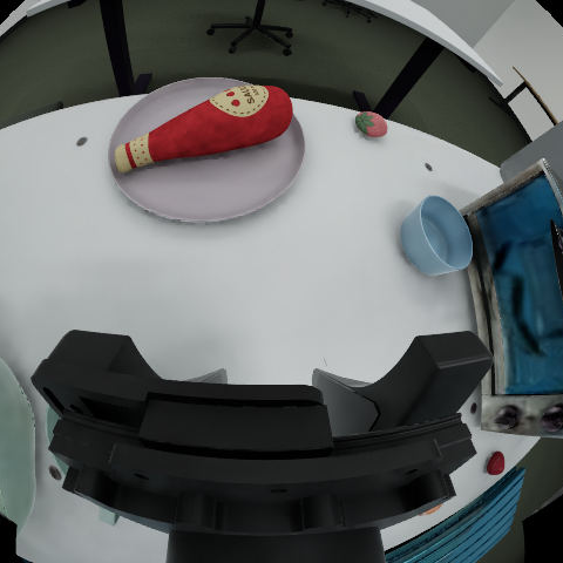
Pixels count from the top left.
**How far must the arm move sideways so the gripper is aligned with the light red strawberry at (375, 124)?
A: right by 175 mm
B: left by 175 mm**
A

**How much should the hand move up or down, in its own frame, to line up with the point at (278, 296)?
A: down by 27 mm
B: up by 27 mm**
A

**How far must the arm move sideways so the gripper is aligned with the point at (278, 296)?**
right by 9 mm

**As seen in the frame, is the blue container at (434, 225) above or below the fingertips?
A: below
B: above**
B

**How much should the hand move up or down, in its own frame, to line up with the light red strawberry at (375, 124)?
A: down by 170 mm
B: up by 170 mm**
B

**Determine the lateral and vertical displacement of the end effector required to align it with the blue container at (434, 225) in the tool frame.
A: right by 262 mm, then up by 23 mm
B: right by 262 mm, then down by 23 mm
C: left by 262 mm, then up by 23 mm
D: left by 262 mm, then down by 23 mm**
A

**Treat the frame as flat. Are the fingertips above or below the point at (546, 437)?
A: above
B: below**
A

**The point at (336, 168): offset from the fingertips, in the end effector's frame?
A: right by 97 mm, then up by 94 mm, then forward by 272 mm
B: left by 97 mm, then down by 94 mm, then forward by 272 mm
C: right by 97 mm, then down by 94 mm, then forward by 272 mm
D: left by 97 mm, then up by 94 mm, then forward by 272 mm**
A

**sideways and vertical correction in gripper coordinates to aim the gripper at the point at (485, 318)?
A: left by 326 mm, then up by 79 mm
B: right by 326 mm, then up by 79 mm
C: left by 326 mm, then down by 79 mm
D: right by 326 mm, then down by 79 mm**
D

